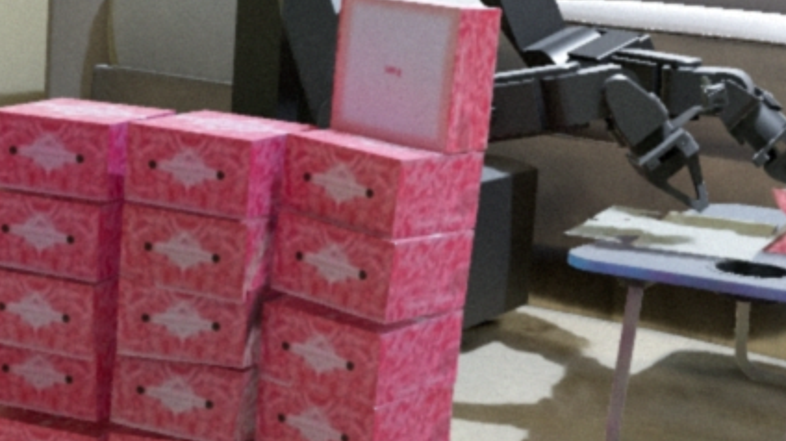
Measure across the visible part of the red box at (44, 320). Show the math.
Real span ≈ 8.0 cm
Edge pixels: (42, 350), (49, 274)
Span in the image = √((49 − 42)² + (350 − 274)²) = 76 px
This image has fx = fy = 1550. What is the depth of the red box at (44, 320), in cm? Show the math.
Distance from the camera = focal length × real span ÷ span in the image = 1550 × 8.0 ÷ 76 = 163.2 cm
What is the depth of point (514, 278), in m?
2.296
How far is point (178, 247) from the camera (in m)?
1.504
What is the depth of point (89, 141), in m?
1.532
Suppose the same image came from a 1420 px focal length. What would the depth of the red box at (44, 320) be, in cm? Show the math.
Distance from the camera = focal length × real span ÷ span in the image = 1420 × 8.0 ÷ 76 = 149.5 cm
